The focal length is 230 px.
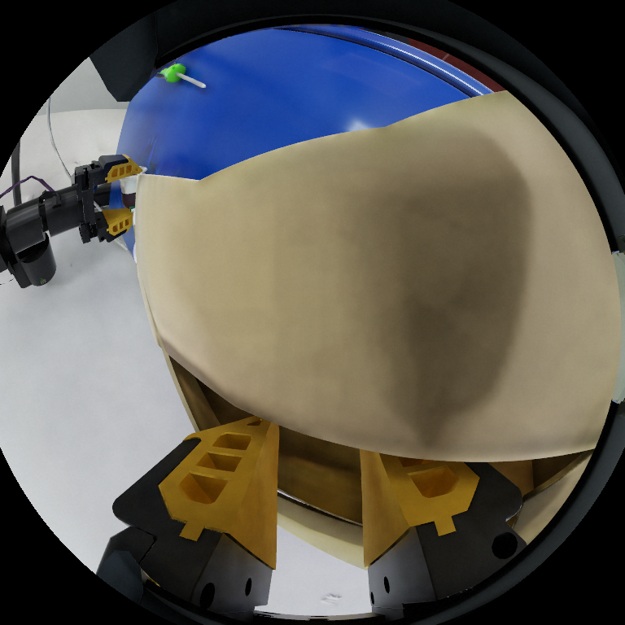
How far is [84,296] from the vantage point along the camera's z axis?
0.794ft

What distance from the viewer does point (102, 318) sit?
0.816 ft

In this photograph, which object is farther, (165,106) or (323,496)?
(165,106)

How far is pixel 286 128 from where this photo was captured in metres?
0.13

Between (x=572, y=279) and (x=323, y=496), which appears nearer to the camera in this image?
(x=572, y=279)

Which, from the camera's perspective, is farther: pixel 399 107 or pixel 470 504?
pixel 399 107

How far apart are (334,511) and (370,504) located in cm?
3.4

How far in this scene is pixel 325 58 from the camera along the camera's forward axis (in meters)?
0.09

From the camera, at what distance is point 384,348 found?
0.04 meters

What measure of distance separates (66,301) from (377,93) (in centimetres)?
44.8

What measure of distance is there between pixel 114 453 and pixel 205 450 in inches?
10.17

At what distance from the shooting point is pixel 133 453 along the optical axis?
18.0 cm

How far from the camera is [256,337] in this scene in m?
0.05

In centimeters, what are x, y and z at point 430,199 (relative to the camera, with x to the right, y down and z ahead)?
(1.6, -1.5, 2.6)

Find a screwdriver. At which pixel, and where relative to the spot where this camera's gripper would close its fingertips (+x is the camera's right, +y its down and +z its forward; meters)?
[191, 80], offset (-0.125, -0.277, 0.041)

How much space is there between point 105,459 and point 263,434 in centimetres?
26.9

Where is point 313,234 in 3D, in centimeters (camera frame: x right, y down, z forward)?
(0.0, -1.2, 3.5)

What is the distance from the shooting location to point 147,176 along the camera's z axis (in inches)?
2.24
